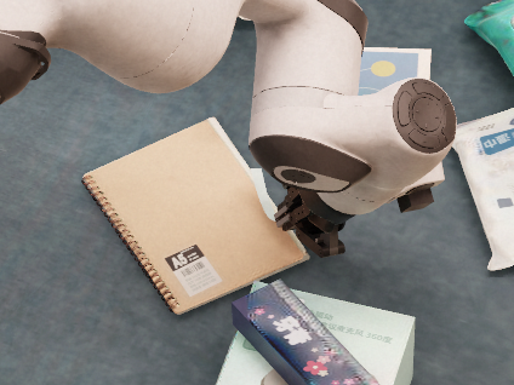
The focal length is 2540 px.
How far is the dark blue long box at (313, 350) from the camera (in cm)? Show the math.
Actual span ≈ 6.2 cm
Endpoints: (283, 378), (332, 334)
Apparent span = sqrt((332 - 283)^2 + (378 - 334)^2) = 66 px
Distance from the camera = focal length * actual span / apparent span = 2540 * 6.2 / 66 = 238.6 cm
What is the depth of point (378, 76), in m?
2.72
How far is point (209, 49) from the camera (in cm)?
210.5
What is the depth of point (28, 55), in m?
2.02
